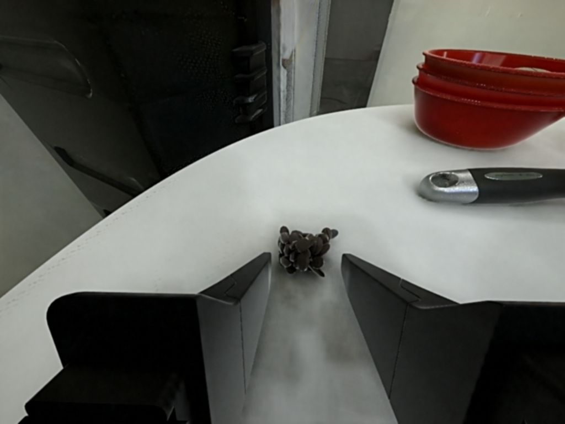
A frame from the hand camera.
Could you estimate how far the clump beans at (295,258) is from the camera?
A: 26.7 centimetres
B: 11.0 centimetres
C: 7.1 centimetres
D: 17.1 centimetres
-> B
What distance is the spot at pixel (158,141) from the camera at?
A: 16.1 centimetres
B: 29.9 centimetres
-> B
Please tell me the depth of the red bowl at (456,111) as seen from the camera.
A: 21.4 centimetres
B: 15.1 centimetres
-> A
